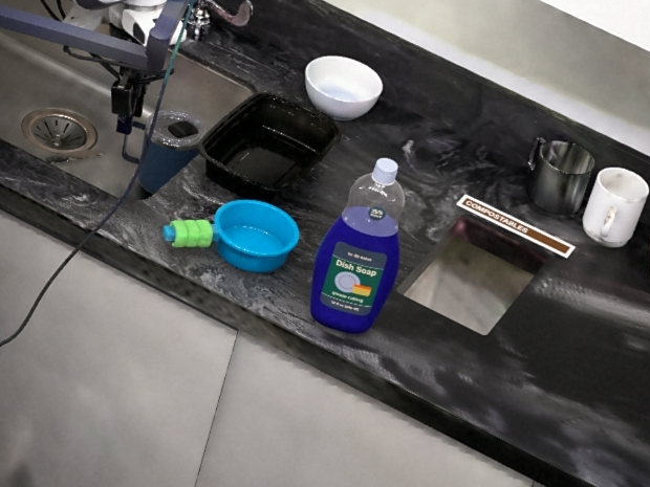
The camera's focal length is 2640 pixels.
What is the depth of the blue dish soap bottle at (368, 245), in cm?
350.8
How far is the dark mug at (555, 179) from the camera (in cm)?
408.7
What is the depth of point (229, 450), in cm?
368.6
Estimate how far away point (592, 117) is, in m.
3.912
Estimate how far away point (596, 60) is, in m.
3.865
